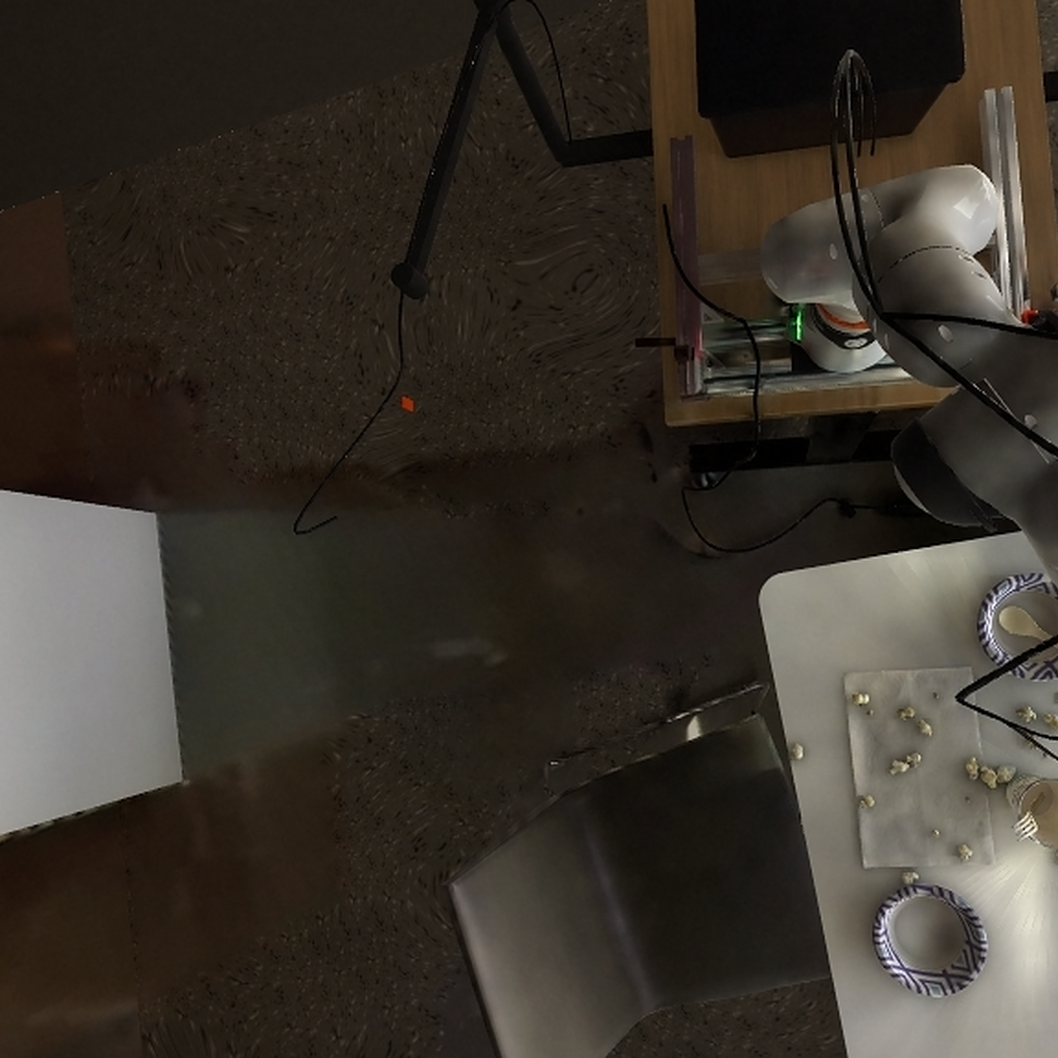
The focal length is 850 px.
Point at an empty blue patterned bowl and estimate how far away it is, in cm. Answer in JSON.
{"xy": [908, 943], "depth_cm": 122.6}
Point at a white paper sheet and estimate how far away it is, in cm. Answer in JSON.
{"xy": [906, 840], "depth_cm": 123.7}
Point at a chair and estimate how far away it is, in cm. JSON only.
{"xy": [658, 911], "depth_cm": 162.4}
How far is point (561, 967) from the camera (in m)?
1.469
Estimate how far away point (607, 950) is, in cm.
159.6
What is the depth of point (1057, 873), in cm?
118.8
